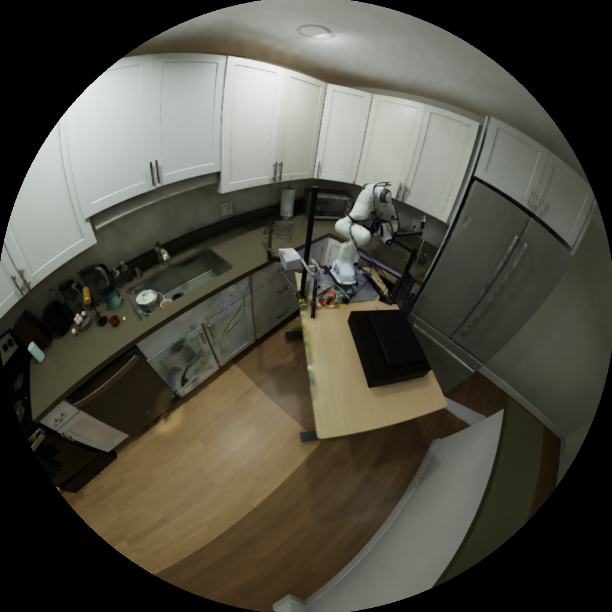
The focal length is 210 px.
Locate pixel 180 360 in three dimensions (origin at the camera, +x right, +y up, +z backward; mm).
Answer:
(-843, -368, -1233)

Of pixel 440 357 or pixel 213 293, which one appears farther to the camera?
pixel 440 357

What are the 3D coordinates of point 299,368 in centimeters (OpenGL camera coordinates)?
(-6.3, -56.9, -188.4)

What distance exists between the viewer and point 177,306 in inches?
40.97

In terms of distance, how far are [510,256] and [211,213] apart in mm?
2181

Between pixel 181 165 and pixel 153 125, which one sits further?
pixel 181 165

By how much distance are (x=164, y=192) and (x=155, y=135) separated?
338mm

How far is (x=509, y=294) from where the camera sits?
966 millimetres

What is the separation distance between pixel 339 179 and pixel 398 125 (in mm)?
759

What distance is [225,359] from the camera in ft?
5.454

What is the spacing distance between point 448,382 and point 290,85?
2.792m

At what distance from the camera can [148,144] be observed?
24.27 inches

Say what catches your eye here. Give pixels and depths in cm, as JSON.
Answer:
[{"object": "black flat box", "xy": [407, 351], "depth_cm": 100.7}, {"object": "sink cabinet door", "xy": [225, 330], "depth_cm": 148.2}]

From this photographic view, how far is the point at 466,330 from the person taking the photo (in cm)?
127.4

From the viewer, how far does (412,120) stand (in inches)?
42.15

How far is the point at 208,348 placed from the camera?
1406 millimetres

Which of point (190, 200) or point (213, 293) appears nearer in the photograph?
point (213, 293)

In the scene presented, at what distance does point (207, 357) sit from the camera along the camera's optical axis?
1442 millimetres
